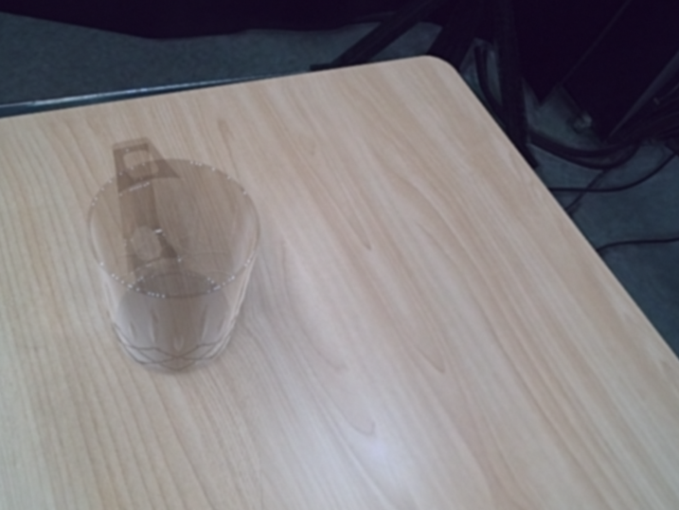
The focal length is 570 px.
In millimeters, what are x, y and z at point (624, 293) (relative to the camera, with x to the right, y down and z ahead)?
(213, 29, 436)

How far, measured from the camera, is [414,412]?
34.1 cm

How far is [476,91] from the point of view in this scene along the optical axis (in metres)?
1.57

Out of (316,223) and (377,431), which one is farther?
(316,223)

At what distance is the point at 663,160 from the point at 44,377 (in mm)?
1715

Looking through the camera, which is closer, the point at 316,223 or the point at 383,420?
the point at 383,420

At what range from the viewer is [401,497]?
313 mm

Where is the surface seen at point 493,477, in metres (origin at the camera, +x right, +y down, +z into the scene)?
(0.089, 0.129, 0.333)

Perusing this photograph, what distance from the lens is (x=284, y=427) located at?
1.039 feet

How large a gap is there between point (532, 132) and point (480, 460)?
51.81 inches

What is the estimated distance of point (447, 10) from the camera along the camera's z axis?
1.65m

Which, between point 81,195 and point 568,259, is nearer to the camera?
point 81,195

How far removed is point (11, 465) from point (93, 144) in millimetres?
216

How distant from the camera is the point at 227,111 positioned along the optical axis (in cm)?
43.6

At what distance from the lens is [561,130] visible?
1571 mm

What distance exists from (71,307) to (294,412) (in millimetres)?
143

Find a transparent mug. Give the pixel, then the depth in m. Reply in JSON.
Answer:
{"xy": [194, 253], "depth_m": 0.335}

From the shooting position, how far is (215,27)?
1.40 m
